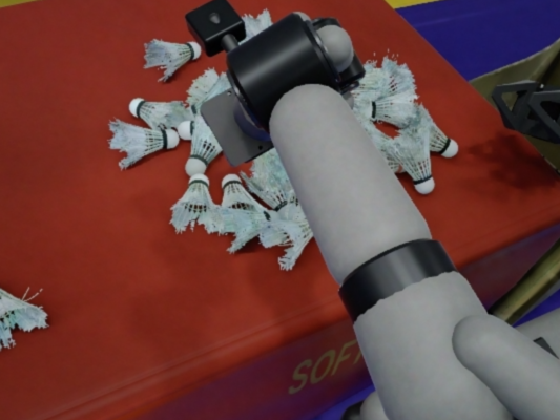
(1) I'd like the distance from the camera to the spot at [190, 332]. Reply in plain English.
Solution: Somewhere near 63.2 cm.
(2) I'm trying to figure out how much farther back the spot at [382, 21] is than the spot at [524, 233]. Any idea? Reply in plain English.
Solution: Depth difference is 23.5 cm.
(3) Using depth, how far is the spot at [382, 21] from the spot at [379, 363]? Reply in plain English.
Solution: 86.2 cm
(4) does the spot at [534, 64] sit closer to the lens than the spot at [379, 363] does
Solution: No
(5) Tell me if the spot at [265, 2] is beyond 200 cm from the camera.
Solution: No
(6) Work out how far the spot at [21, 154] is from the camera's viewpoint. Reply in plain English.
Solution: Looks like 74.4 cm.
